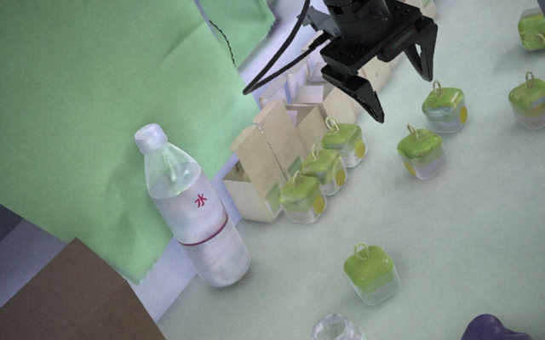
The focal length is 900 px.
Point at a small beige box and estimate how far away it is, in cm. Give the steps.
Pixel: (255, 201)
Edges: (228, 191), (279, 164)
Size in pixels = sqrt((279 - 228)^2 + (191 - 164)^2) = 58 px
Physical size: about 7.1 cm
Distance from the camera = focal length * physical size / size in pixels = 900 * 7.1 / 58 = 110.2 cm
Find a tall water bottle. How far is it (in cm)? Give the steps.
Pixel: (186, 218)
Edges: (171, 230), (220, 199)
Size in pixels = sqrt((220 - 171)^2 + (230 - 199)^2) = 58 px
Physical size: about 6.4 cm
Distance from the camera = focal length * physical size / size in pixels = 900 * 6.4 / 58 = 99.3 cm
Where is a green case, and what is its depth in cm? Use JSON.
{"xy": [523, 99], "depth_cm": 103.5}
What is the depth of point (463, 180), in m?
1.031
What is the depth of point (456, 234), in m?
0.965
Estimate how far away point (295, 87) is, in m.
1.190
